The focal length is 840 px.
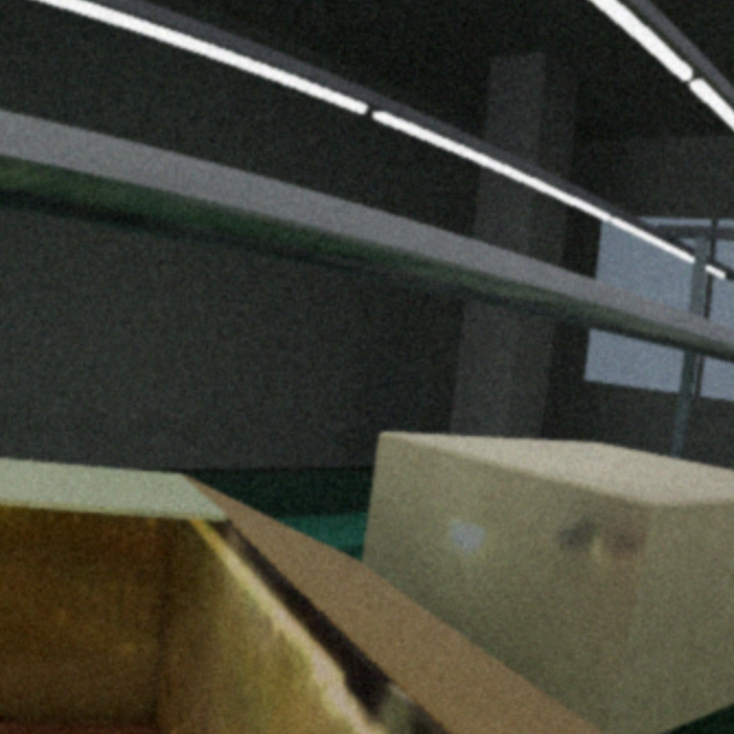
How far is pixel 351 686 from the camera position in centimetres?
31.1

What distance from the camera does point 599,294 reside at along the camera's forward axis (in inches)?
59.70

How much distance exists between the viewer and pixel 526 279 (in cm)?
133.2

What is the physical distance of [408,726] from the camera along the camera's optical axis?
0.266m

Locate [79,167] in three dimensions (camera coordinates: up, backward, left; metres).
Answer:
(0.193, -0.761, 0.274)

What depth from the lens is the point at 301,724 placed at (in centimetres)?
35.3

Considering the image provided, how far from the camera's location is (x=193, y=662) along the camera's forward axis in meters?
0.543

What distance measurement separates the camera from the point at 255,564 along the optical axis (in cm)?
43.8

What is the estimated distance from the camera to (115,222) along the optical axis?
1200 millimetres

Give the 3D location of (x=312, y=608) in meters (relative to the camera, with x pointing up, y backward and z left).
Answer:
(-0.107, -0.364, 0.024)

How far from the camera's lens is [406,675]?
1.007 feet

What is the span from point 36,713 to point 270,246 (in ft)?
3.139

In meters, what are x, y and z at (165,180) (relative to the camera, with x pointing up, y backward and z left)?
(0.192, -0.834, 0.206)
